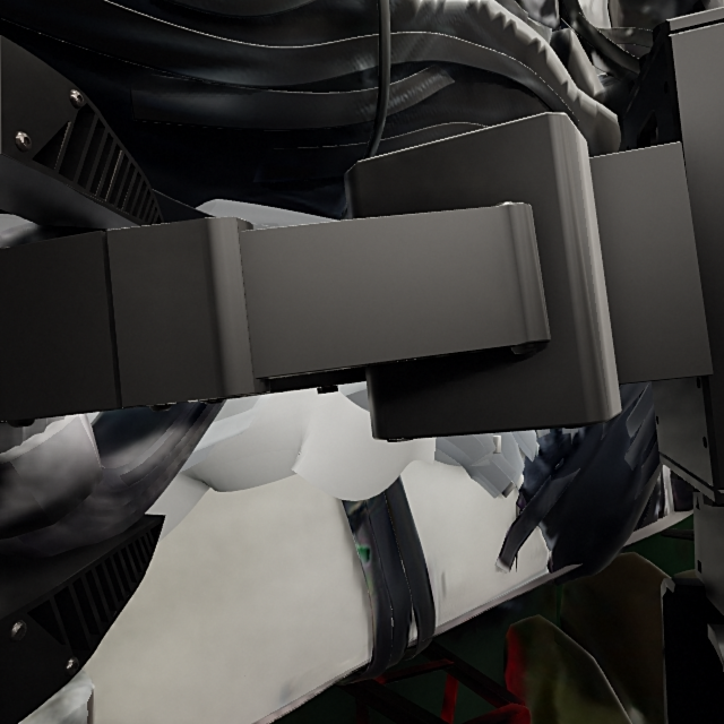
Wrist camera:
the black straps at <373, 518> vs point <389, 156> nearer camera:
Point <389, 156>.
measured depth of point <718, 191>:
0.105m.
range the black straps at <373, 518> to point <391, 28>:
0.376m.
point <722, 66>-to-point <391, 28> depth gap:
0.295m.
straight-line distance point <265, 109> to point <718, 191>:
0.242m.
point <265, 109> camera range:
0.289m.
